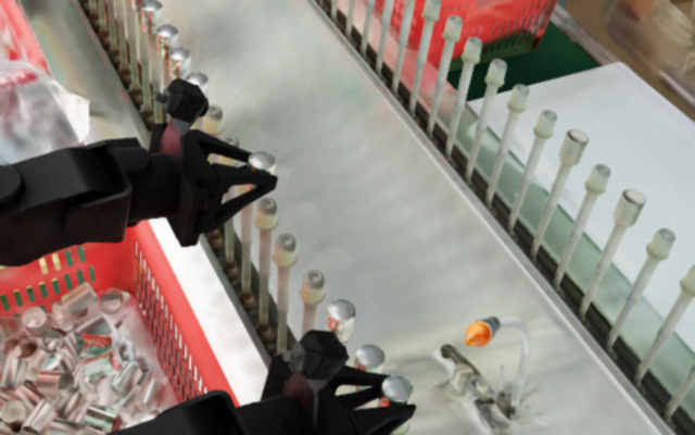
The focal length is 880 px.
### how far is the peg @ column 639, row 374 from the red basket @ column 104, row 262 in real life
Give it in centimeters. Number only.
62.4

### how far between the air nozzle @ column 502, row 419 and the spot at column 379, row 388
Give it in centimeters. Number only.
27.6

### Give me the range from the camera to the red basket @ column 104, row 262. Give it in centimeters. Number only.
102.5

